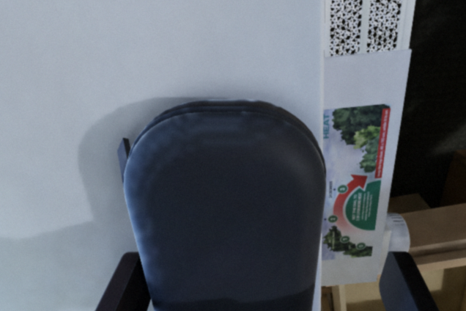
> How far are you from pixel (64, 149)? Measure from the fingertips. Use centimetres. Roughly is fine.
The gap between the jaw tips and pixel (64, 149) is about 9 centimetres.
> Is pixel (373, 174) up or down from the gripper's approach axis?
For pointing at pixel (373, 174), the required vertical shift in the gripper's frame is down.
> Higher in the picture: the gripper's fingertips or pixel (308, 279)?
In the picture, the gripper's fingertips appear higher than pixel (308, 279).
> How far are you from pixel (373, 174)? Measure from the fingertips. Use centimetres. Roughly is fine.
The gap between the jaw tips and pixel (373, 174) is about 23 centimetres.
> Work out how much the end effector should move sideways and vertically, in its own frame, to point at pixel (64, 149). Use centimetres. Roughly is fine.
The alignment correction needed for pixel (64, 149) in the end effector's frame is 8 centimetres left and 4 centimetres up.
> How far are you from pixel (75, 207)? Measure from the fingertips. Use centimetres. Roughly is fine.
The gap between the jaw tips and pixel (75, 207) is about 8 centimetres.
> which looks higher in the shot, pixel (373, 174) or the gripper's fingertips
Pixel (373, 174) is higher in the shot.
